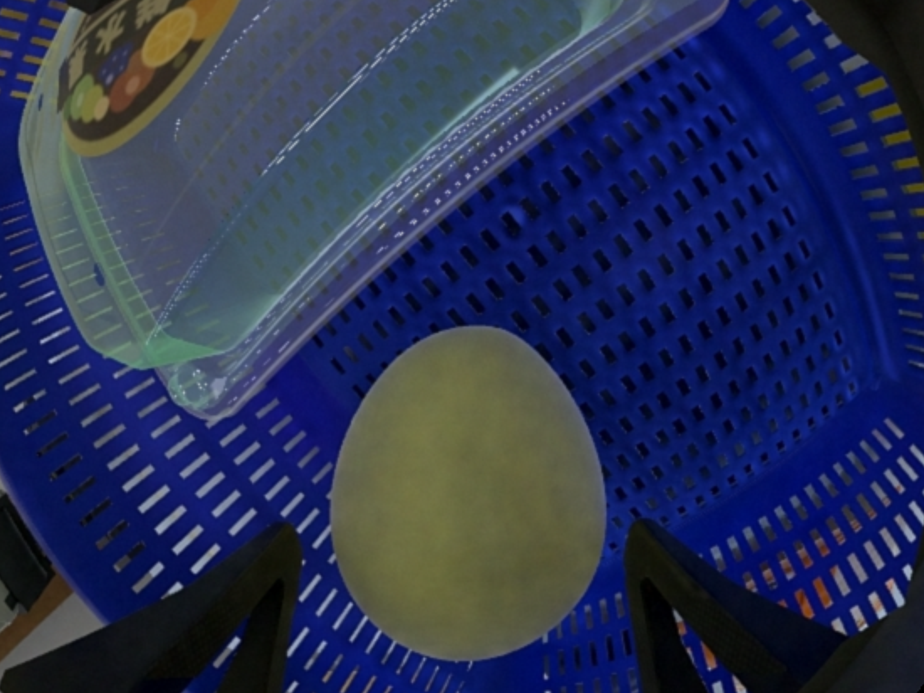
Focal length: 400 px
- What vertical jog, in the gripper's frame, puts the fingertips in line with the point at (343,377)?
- The up/down offset of the point at (343,377) from the tool axis, in the tool frame, is 18 mm up.
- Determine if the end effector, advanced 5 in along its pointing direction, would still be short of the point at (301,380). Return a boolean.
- False
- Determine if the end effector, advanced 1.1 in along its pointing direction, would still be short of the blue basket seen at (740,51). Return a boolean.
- True
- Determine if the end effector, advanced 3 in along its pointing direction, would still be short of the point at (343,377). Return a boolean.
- False
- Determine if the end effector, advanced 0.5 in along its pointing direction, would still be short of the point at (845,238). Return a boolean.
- True
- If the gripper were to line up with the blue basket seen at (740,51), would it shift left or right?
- Right for the blue basket seen at (740,51).
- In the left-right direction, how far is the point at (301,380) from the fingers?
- Roughly 60 mm to the left for the point at (301,380).
